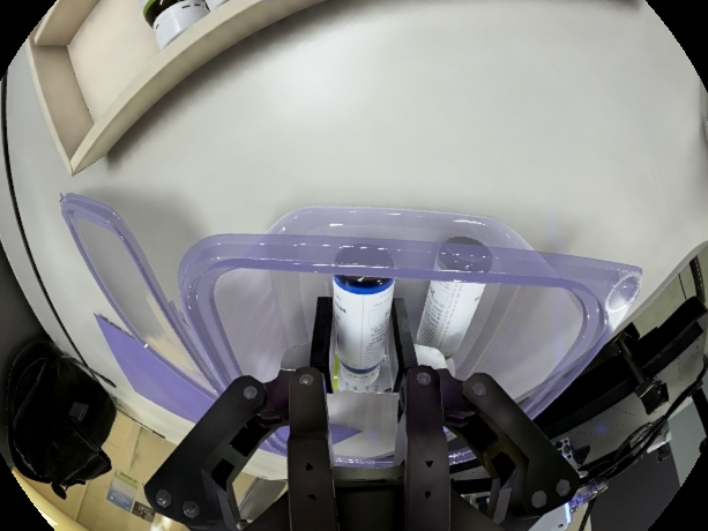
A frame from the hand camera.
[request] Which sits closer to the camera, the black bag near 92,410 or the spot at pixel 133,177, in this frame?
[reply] the spot at pixel 133,177
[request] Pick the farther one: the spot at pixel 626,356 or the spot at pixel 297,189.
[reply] the spot at pixel 626,356
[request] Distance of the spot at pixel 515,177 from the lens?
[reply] approximately 9.6cm
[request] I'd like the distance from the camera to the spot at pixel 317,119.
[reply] approximately 9.2cm
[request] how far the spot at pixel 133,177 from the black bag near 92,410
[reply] approximately 74.4cm
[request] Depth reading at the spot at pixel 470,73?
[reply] approximately 7.5cm
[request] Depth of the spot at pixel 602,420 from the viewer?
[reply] approximately 19.2cm
